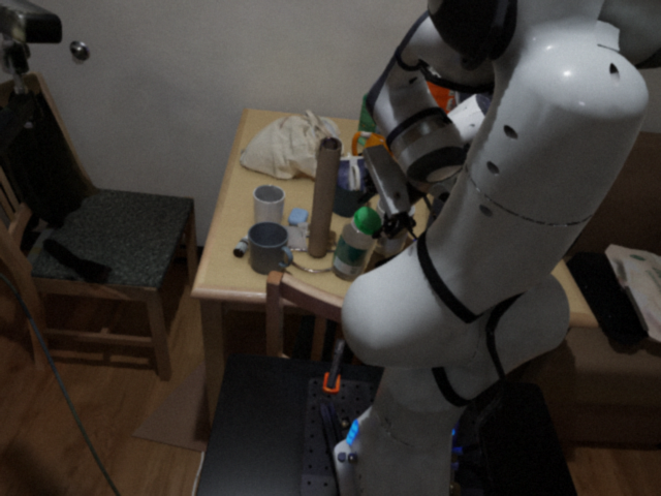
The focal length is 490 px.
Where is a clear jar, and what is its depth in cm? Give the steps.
Pixel: (352, 257)
Opposite edges: (337, 242), (370, 255)
Size in pixels = √((370 − 337)² + (255 − 242)²) = 35 px
Real size ≈ 7.6 cm
Distance from the camera = focal length × real size / size in pixels = 490 × 7.6 / 35 = 106.4 cm
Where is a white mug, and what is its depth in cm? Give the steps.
Pixel: (270, 196)
Opposite edges: (253, 204), (284, 204)
Size in pixels = 284 − 253 = 31 px
Real size ≈ 7.3 cm
Distance from the camera = focal length × real size / size in pixels = 490 × 7.3 / 31 = 115.4 cm
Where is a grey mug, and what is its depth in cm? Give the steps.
Pixel: (263, 259)
Opposite edges: (248, 250), (286, 245)
Size in pixels = √((286 − 248)² + (250 − 245)²) = 38 px
Real size ≈ 8.2 cm
Distance from the camera = focal length × real size / size in pixels = 490 × 8.2 / 38 = 105.7 cm
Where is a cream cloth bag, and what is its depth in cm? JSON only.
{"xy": [300, 136], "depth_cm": 135.9}
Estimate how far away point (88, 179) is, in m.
1.752
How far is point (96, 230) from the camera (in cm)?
158.9
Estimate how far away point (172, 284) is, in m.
2.094
